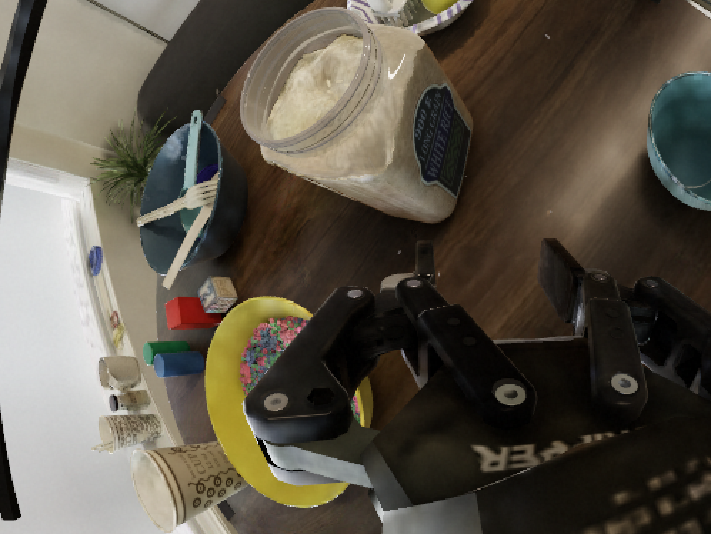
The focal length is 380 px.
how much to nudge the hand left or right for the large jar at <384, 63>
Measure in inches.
Best guess: 1.9 in to the left.

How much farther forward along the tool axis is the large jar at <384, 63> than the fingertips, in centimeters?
About 5.5 cm.

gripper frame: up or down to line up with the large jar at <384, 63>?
Go up.

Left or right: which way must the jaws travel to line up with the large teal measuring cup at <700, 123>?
Pretty sure it's right.

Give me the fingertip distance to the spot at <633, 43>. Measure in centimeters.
24.9 cm away.

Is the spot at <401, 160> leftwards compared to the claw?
yes

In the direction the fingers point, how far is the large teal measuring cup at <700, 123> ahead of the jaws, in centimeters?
Roughly 8.7 cm.

